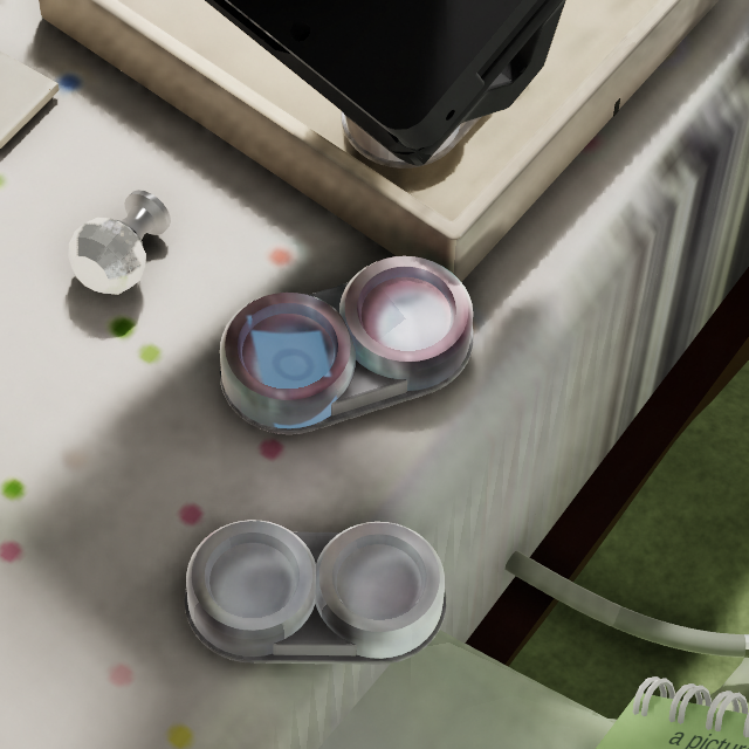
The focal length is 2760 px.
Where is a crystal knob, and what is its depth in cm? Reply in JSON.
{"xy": [105, 253], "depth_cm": 62.9}
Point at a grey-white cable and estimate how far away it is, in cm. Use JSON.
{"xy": [681, 633], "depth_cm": 72.2}
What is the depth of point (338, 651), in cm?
59.5
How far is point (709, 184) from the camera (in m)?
0.692
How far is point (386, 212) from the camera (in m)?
0.636
